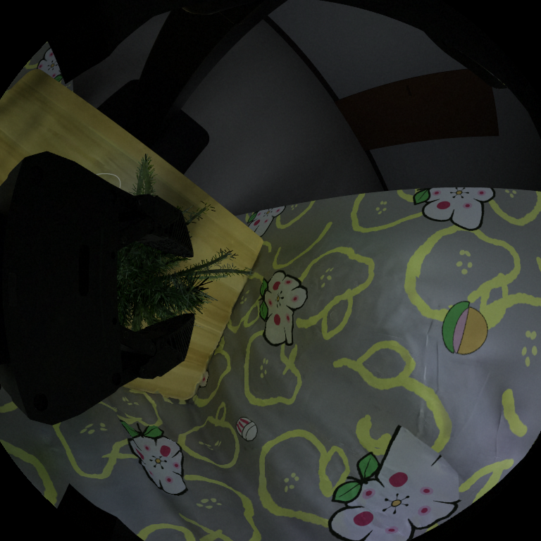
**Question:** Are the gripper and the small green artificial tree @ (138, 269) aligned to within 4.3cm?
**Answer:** No

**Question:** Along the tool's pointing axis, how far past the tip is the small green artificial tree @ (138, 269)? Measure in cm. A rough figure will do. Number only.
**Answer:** 1

